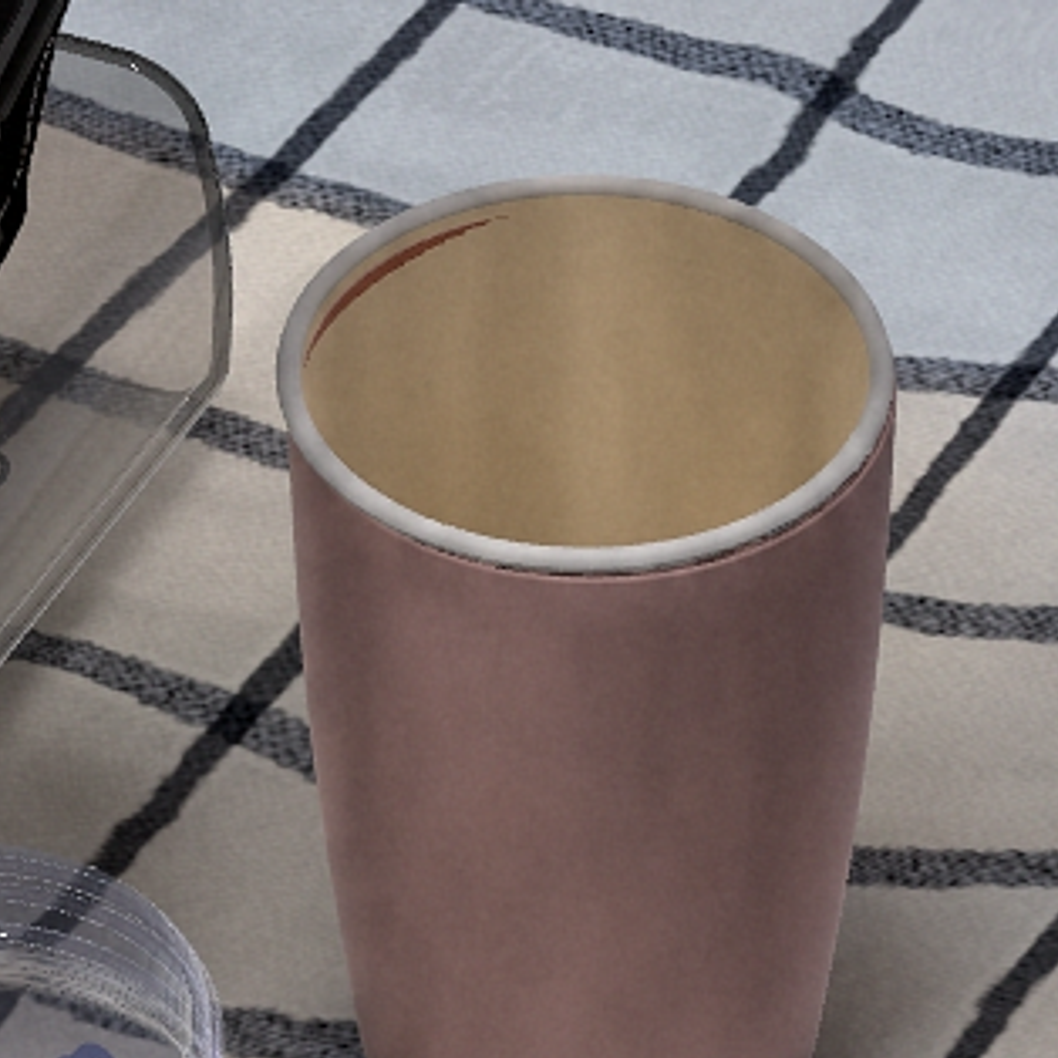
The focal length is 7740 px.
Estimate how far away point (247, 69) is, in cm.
113.8
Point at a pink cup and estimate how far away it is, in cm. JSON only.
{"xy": [638, 921], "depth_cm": 93.3}
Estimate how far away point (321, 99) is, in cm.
113.3
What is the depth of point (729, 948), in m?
0.943
